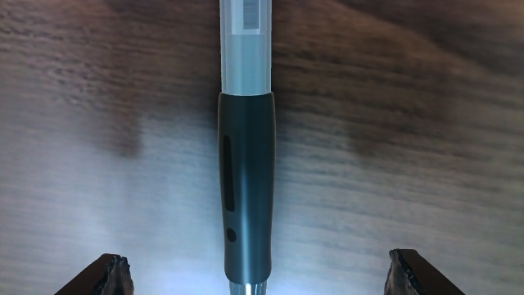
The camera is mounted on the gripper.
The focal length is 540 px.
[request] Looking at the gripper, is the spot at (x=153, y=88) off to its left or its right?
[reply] Left
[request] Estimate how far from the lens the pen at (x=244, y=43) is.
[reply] 10.2cm
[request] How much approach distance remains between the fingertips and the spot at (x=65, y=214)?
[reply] 2.6cm
